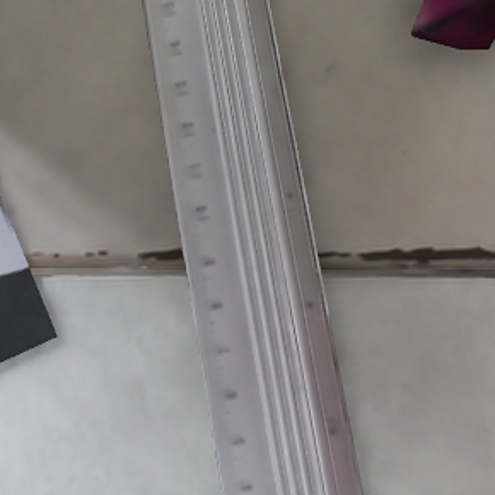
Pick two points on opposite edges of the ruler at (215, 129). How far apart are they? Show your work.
Actual size ≈ 3.0 cm
Edges: (164, 139), (289, 115)
Apparent size = √((289 − 164)² + (139 − 115)²) = 127 px
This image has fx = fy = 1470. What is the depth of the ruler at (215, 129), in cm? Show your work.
Distance from the camera = focal length × actual size ÷ apparent size = 1470 × 3.0 ÷ 127 = 34.7 cm
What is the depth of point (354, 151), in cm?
34.2
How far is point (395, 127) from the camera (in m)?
0.34
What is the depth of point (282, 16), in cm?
35.1
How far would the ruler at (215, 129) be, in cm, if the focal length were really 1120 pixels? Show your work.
Distance from the camera = focal length × actual size ÷ apparent size = 1120 × 3.0 ÷ 127 = 26.5 cm
